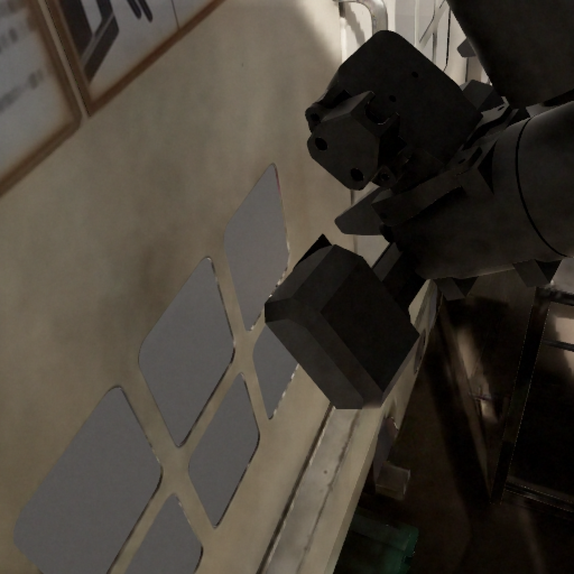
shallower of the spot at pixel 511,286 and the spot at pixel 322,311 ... spot at pixel 322,311
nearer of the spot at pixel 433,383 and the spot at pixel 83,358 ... spot at pixel 83,358
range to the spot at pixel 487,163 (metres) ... 0.234
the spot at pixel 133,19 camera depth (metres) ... 0.256
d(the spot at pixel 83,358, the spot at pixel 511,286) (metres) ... 1.775
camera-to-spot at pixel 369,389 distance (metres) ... 0.247
